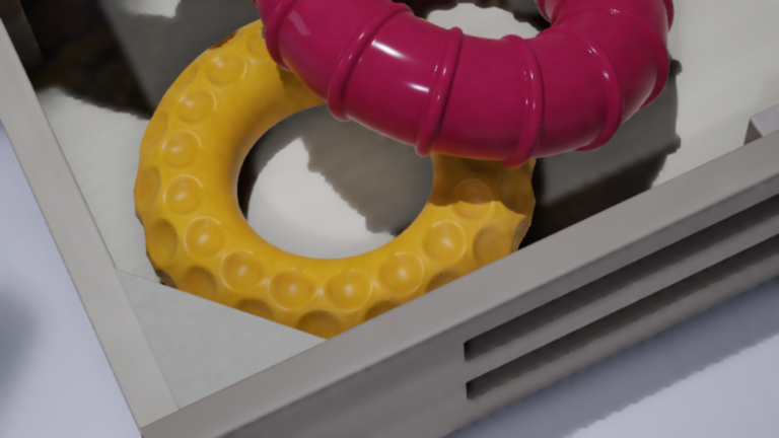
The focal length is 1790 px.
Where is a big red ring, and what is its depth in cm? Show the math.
Location: (483, 95)
Opposite edges: (304, 84), (666, 84)
Size in pixels = 666 - 304 = 362 px
True size ≈ 7.9 cm
Depth = focal length × true size / size in pixels = 1790 × 7.9 / 362 = 39.1 cm
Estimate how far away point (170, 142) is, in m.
0.390
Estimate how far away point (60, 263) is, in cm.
40.6
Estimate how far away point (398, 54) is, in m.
0.358
